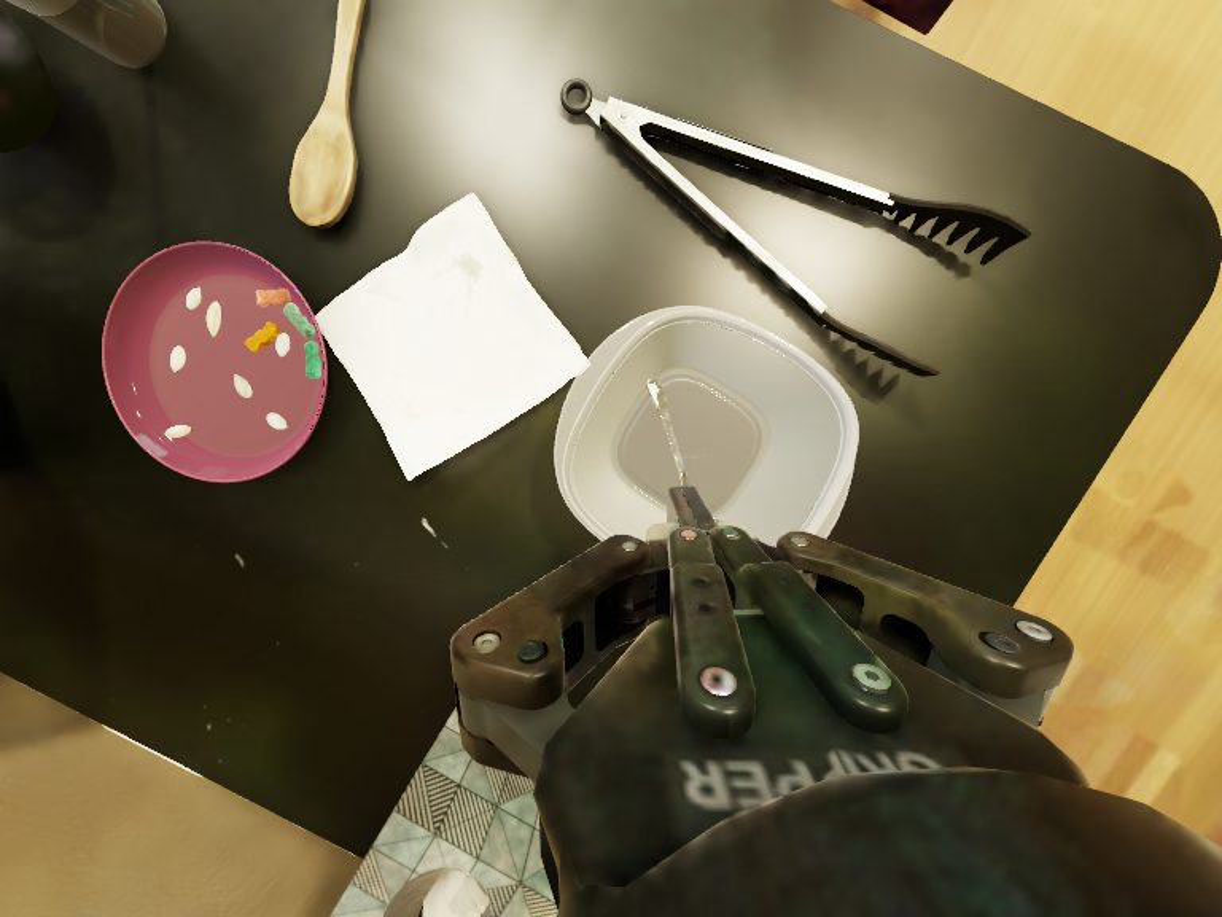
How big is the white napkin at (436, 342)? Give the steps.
True size ≈ 16.4 cm
Edge pixels: (361, 393), (528, 282)
Size in the image = √((528 − 361)² + (393 − 282)²) = 201 px
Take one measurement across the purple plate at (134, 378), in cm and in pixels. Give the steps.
True size ≈ 18.9 cm
Edge pixels: (214, 241), (214, 482)
Size in the image = 482 − 241 = 241 px
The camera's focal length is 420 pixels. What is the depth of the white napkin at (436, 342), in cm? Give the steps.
Distance from the camera = focal length × true size / size in the image = 420 × 16.4 / 201 = 34.3 cm
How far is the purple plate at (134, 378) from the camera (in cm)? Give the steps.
Distance from the camera = focal length × true size / size in the image = 420 × 18.9 / 241 = 32.9 cm
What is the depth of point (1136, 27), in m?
0.894
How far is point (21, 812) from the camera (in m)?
0.326
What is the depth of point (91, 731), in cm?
39.0
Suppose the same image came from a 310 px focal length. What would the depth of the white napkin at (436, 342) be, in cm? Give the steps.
Distance from the camera = focal length × true size / size in the image = 310 × 16.4 / 201 = 25.3 cm
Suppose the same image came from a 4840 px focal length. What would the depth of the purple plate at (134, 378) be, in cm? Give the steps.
Distance from the camera = focal length × true size / size in the image = 4840 × 18.9 / 241 = 379.6 cm
